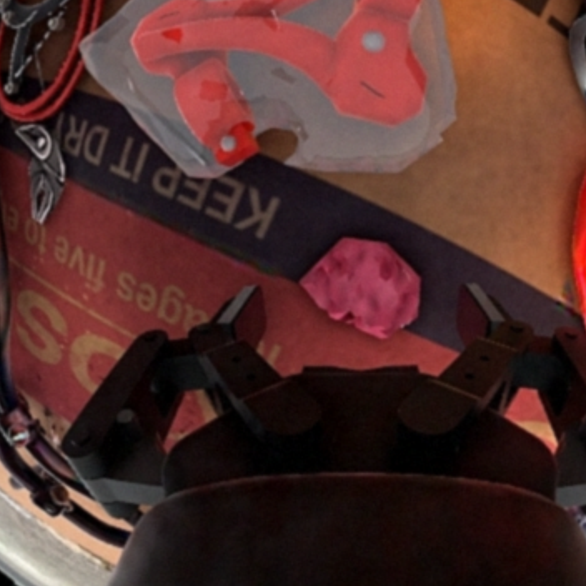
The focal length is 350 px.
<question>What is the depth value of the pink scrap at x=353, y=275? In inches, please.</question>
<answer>I'd say 6.5in.</answer>
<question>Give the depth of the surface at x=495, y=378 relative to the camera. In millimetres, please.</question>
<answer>Its depth is about 67mm.</answer>
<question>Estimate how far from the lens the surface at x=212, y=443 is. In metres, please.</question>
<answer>0.068m or so.</answer>
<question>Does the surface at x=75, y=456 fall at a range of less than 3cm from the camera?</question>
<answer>No</answer>
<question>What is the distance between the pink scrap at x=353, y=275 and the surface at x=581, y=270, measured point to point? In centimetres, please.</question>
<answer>I'd say 12.4cm.</answer>
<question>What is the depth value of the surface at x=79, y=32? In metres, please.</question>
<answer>It's about 0.135m away.</answer>
